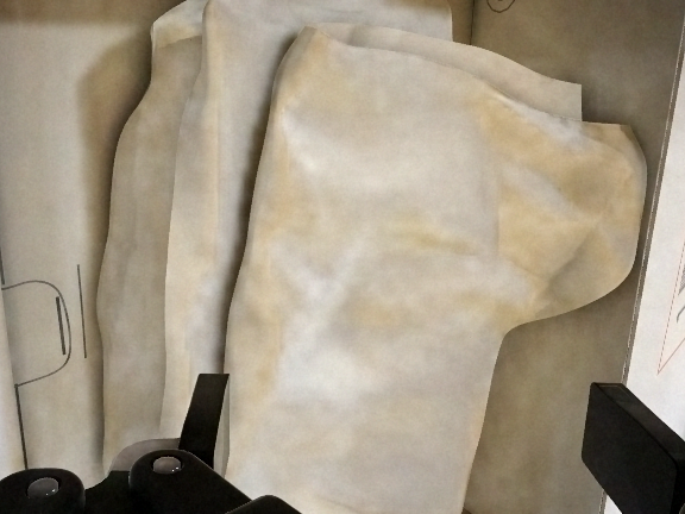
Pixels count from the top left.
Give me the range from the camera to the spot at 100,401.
Looks like 34.1 cm.

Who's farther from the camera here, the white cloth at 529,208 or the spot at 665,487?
Probably the white cloth at 529,208.

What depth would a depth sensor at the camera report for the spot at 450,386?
I'd estimate 38.3 cm.

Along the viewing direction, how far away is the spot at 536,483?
43.7 cm, roughly.

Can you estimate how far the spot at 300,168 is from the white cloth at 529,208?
14.2 cm

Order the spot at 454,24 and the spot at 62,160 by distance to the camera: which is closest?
That's the spot at 62,160.

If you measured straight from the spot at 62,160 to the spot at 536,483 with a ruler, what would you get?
About 35.0 cm apart.

